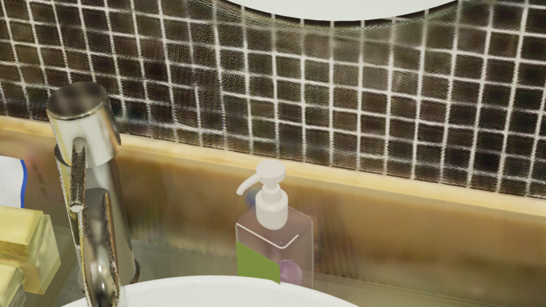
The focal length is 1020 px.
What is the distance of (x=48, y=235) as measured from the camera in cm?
85.0

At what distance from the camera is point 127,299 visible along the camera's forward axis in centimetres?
79.7

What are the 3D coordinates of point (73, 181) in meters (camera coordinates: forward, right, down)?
(0.699, -0.137, 0.019)

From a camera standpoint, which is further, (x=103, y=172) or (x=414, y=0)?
(x=103, y=172)

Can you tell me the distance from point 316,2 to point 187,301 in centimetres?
26.2

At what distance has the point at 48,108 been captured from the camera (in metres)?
0.734

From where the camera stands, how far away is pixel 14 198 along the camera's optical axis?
0.864 metres

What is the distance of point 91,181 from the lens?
770mm

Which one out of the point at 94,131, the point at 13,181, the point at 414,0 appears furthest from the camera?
the point at 13,181

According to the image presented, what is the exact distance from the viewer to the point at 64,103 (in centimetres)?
73.7

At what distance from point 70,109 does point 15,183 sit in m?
0.160

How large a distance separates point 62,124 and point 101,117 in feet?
0.092

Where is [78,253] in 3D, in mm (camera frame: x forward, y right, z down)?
(835, -160, 82)

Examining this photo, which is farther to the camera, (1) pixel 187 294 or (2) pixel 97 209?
(1) pixel 187 294

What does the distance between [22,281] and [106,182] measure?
134mm

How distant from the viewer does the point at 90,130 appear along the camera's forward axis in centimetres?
73.2

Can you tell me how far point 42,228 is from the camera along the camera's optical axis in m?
0.823

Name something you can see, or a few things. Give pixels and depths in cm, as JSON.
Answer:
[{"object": "box", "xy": [19, 295], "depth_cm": 84.1}, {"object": "chrome tap", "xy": [69, 116], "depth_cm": 72.4}]
